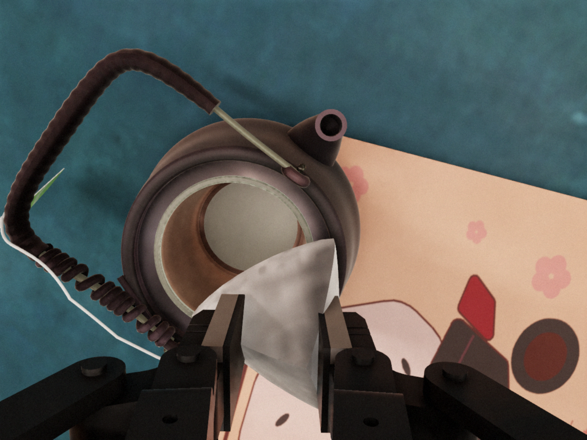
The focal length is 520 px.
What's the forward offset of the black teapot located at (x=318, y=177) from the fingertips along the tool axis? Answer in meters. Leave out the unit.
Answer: 0.041
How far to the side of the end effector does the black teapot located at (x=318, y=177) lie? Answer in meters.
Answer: 0.013 right
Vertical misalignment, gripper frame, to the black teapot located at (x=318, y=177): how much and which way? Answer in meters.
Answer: 0.040 up
